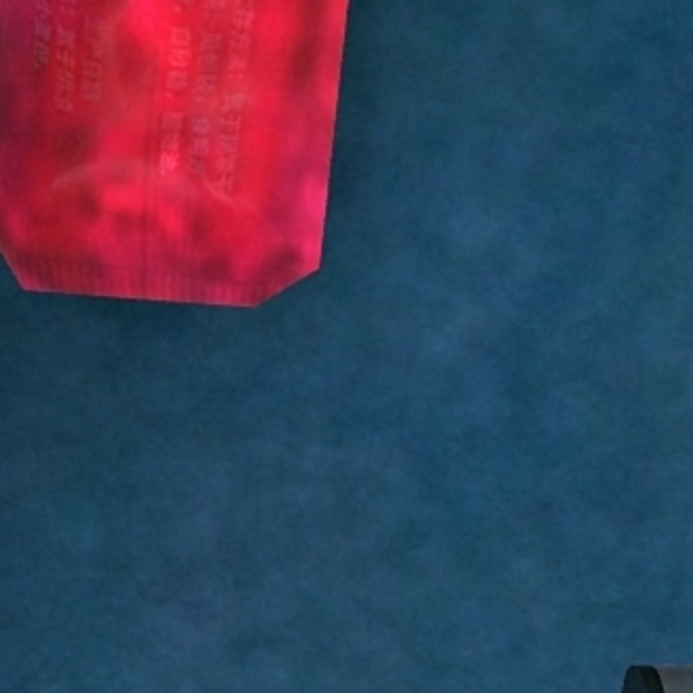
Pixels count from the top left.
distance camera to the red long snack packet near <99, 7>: 0.16 meters
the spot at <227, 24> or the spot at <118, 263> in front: the spot at <227, 24>
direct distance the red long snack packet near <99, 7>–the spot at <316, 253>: 0.06 meters
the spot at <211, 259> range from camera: 0.19 meters
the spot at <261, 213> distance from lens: 0.19 meters
